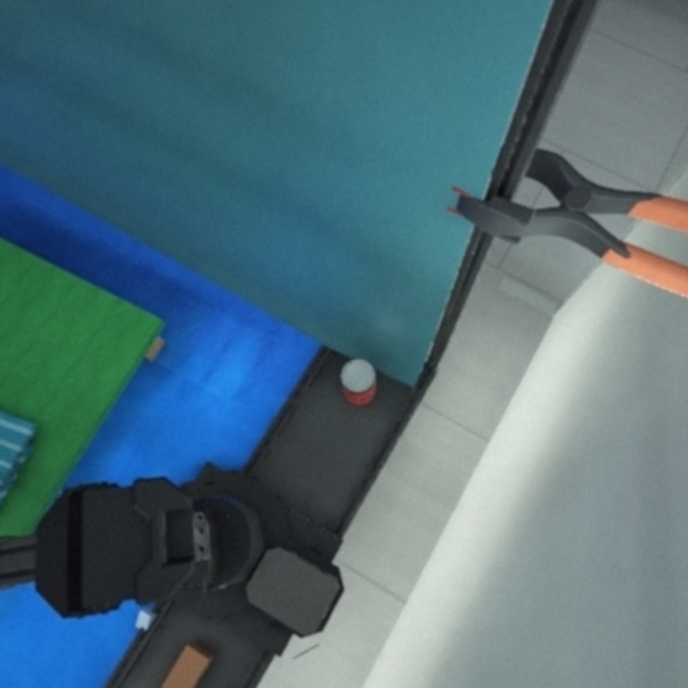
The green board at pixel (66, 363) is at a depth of 92 cm.
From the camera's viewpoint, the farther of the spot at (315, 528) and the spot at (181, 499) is the spot at (315, 528).
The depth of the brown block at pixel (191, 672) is 85 cm.
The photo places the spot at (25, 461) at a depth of 88 cm.
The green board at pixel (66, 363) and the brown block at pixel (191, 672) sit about 50 cm from each other.
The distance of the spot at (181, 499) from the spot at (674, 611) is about 37 cm.
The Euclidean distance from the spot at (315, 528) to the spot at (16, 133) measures 80 cm.
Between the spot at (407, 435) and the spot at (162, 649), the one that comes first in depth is the spot at (162, 649).
